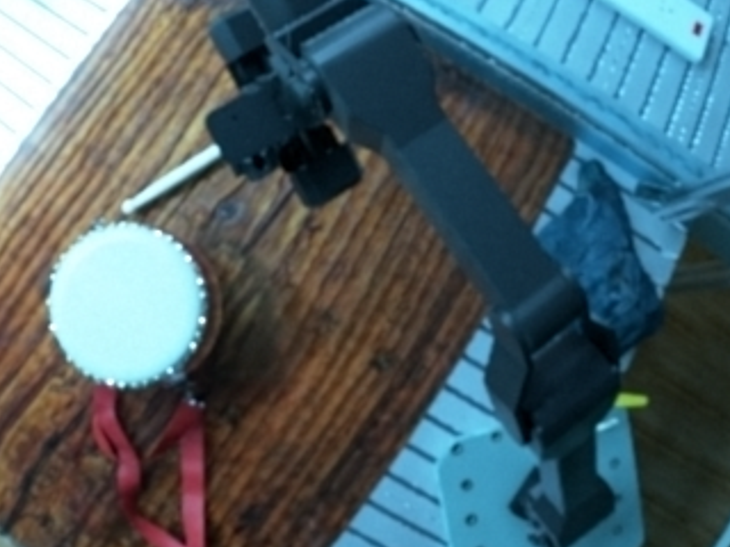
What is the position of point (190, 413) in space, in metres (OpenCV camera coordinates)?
(-0.188, 0.162, 0.680)

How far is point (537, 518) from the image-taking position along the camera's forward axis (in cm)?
58.8

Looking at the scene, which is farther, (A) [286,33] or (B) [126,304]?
(B) [126,304]

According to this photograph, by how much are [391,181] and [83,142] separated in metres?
0.378

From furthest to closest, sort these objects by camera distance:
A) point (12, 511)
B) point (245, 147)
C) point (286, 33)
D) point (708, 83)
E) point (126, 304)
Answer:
point (708, 83), point (12, 511), point (126, 304), point (245, 147), point (286, 33)

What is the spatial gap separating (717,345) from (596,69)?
1159mm

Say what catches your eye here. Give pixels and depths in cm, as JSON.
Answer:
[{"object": "drum", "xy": [112, 286], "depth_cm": 58.2}]

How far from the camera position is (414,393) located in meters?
0.724

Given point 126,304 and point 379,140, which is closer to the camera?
point 379,140

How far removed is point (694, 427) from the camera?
1522mm

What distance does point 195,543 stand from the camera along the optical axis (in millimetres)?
670

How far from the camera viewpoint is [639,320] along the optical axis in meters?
0.700

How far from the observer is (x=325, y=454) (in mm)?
711

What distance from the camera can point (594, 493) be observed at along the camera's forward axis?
1.782ft

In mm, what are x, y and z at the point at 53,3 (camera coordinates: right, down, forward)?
(-415, -350, 710)

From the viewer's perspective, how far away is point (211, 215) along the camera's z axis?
71.4 cm

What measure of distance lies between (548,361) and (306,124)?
25.1 centimetres

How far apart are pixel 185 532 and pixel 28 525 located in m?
0.200
